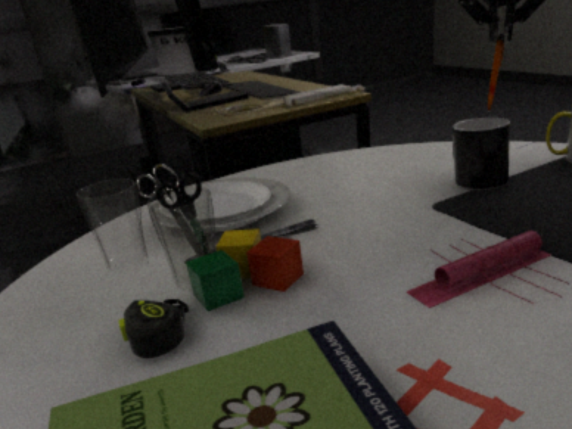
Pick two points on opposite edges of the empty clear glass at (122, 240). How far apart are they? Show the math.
Physical size: about 13.6 cm
Endpoints: (103, 181), (133, 272)
Size in the image = sqrt((133 - 103)^2 + (272 - 181)^2) = 96 px
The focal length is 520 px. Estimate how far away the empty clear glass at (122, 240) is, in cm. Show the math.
Distance = focal length * physical size / size in the image = 520 * 13.6 / 96 = 73.7 cm
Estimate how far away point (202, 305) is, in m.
0.639
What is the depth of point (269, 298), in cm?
63.8
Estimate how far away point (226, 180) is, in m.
0.995
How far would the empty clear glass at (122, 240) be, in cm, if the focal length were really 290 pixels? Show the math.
Distance = focal length * physical size / size in the image = 290 * 13.6 / 96 = 41.1 cm
